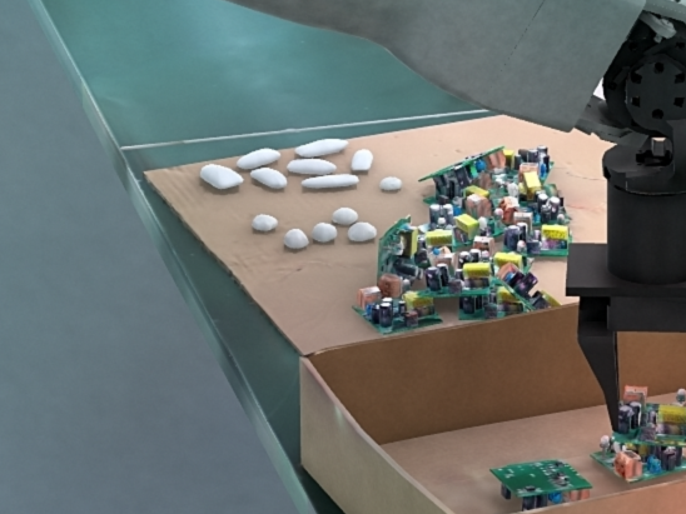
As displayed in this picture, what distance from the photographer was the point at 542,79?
84.79 inches

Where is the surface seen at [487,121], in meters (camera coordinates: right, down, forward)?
(0.106, -0.099, 2.914)

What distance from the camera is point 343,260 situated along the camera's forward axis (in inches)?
105.77

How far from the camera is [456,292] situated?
8.508ft

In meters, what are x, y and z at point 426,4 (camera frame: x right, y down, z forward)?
(0.044, -0.135, 2.117)

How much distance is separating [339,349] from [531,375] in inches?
5.16

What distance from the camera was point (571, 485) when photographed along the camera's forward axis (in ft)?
7.686

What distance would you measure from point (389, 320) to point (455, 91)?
45.6cm

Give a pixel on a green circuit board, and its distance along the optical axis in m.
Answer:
(642, 425), 2.299 m

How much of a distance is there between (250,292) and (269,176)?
18.1 cm

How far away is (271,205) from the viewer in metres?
2.777

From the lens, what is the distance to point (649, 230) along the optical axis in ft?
7.281

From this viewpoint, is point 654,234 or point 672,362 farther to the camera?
point 672,362

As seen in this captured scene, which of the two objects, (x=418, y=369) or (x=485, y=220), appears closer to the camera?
(x=418, y=369)

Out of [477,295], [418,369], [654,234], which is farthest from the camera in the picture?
[477,295]

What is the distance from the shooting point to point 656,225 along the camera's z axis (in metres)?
2.217

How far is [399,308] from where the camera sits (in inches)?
102.10

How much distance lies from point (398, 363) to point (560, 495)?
145 millimetres
